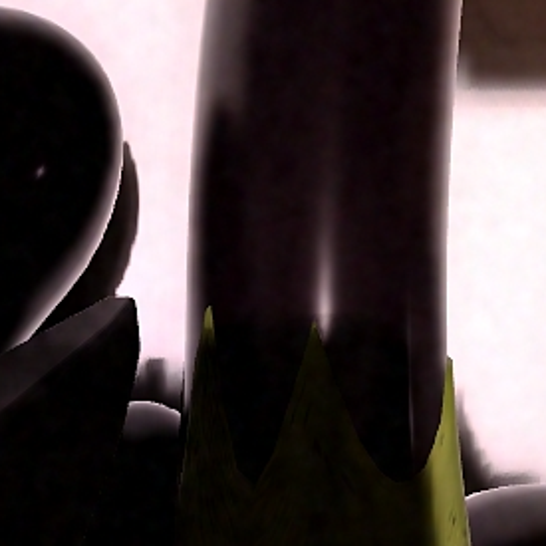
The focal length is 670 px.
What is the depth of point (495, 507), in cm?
14.4
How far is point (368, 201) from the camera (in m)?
0.12
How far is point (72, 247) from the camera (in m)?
0.12
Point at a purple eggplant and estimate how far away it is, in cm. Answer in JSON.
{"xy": [342, 118], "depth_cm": 12.0}
